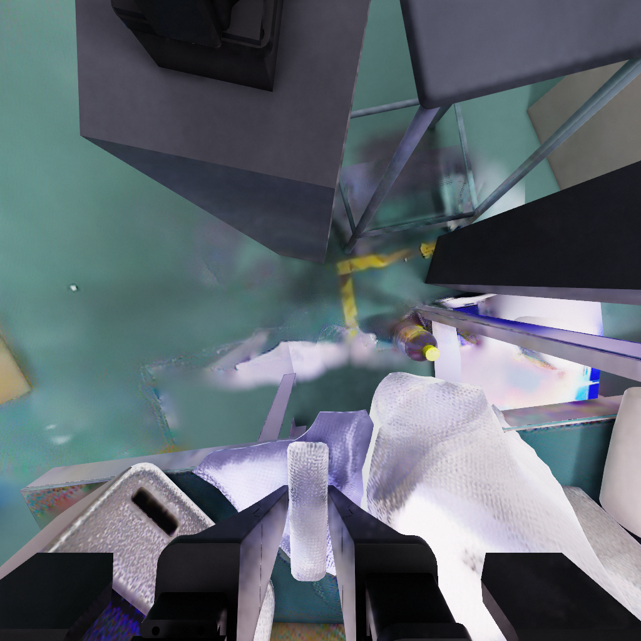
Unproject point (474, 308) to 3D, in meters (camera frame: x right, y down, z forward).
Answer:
(0.405, -0.031, 0.533)

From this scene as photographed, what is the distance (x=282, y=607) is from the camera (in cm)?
17.5

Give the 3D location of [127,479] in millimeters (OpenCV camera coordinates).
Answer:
(-123, 101, 128)

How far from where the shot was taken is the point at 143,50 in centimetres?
10.1

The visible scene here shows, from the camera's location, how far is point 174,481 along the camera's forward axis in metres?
0.150

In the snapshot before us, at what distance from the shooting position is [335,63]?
102 millimetres

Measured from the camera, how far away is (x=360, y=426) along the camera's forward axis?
13.8cm

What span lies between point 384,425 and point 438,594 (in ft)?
0.230

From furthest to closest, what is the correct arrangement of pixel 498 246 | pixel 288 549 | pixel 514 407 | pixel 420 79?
1. pixel 514 407
2. pixel 498 246
3. pixel 420 79
4. pixel 288 549

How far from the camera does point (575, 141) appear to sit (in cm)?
49.8

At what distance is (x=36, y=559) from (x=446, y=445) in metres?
0.176

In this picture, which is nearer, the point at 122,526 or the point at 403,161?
the point at 122,526

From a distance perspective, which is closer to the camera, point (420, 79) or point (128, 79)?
point (128, 79)

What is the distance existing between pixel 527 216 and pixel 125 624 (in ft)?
1.953

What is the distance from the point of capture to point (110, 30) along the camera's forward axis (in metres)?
0.100

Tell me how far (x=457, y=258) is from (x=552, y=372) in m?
0.412

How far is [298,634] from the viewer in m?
0.172
